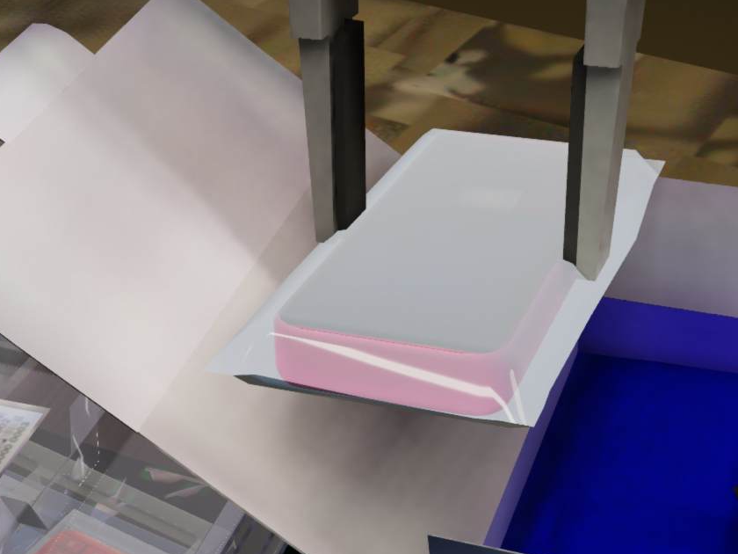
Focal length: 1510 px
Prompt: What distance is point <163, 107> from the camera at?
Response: 354mm

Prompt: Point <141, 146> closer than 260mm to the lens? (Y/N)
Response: N

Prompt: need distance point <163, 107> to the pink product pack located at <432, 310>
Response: 102mm

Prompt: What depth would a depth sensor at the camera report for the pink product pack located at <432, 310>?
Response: 285mm

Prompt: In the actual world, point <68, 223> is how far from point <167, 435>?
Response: 52mm

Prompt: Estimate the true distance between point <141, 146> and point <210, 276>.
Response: 36mm

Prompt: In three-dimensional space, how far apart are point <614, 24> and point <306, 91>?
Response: 67mm

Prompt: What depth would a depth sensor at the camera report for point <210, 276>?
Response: 331mm

